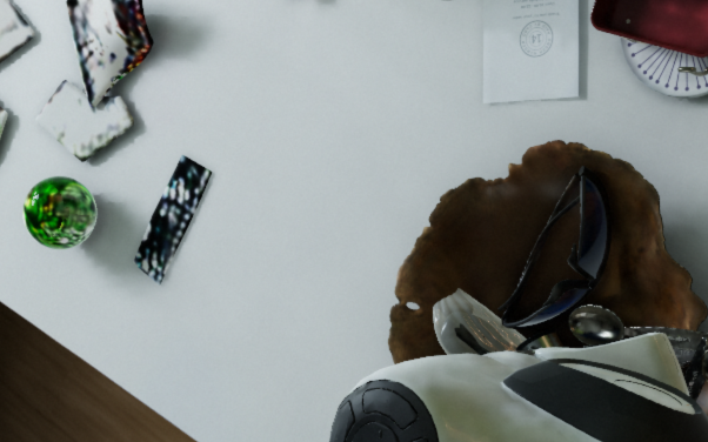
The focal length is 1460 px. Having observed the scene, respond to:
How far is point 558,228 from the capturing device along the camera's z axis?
1.056 metres

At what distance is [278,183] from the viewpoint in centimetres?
122.5

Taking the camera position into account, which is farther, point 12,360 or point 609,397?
point 12,360

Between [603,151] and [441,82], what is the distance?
0.495ft

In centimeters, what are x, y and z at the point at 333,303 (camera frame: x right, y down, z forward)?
(-1.6, 6.7, 118.8)

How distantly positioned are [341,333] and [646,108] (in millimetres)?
310

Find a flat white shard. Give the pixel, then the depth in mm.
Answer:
(82, 129), 1336 mm

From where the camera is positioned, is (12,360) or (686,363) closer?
(686,363)

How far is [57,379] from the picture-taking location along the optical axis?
2.341 meters

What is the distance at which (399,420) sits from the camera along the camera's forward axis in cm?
64.7

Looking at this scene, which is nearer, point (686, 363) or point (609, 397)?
point (609, 397)

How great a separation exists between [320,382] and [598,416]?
568mm

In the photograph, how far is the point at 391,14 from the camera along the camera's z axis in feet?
3.857

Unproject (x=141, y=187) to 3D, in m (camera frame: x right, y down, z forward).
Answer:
(-0.188, -0.030, 1.306)

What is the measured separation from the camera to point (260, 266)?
1230mm

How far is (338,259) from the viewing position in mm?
1188

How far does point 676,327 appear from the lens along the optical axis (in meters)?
0.998

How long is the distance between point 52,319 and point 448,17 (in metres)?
0.477
